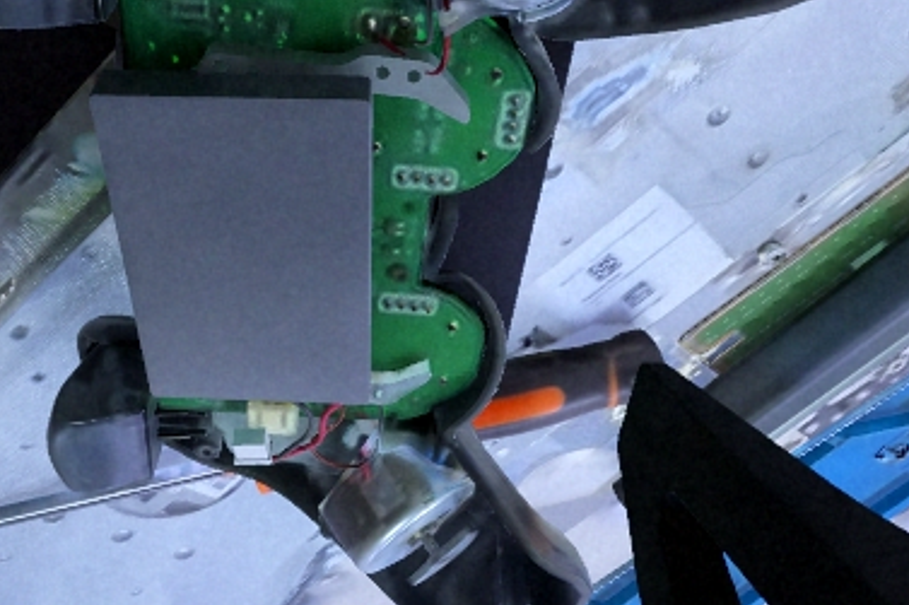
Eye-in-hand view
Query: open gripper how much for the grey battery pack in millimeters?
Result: Around 34 millimeters, I'd say.
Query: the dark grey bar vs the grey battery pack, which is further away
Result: The dark grey bar is farther.
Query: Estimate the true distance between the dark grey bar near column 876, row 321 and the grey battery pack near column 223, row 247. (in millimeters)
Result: Best guess: 160 millimeters.
